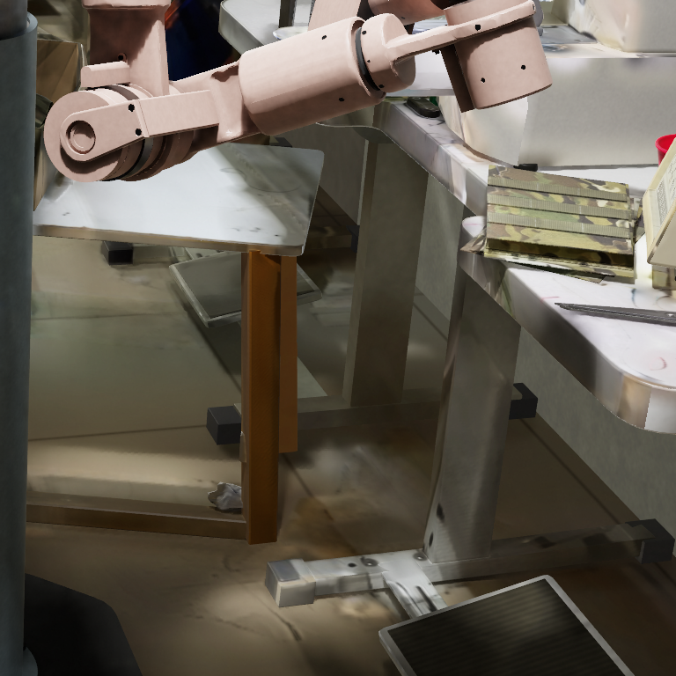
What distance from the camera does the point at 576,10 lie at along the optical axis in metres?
1.868

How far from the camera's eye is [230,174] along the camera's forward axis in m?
2.456

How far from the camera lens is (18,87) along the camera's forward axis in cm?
174.9

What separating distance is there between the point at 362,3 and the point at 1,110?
0.469 m

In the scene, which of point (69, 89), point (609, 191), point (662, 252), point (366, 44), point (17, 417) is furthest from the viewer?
point (69, 89)

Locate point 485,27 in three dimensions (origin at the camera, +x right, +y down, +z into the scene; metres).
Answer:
(0.103, -0.217, 1.275)

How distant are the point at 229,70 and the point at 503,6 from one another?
227 mm

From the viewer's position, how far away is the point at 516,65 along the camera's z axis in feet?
4.210

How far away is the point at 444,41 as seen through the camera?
50.98 inches

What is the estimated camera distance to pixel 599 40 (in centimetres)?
183.8

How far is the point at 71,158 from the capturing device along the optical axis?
1308mm

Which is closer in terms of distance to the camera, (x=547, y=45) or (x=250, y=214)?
(x=547, y=45)

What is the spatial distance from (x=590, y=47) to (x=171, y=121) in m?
0.637

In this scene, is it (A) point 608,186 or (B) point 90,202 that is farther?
(B) point 90,202

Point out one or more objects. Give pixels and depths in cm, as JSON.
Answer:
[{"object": "camouflage webbing panel", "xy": [537, 207], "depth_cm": 165.1}]

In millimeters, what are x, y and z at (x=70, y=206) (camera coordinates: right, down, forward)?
(-336, -166, 2295)

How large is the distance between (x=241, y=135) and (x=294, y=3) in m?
0.626

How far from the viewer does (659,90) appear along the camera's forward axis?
6.002 feet
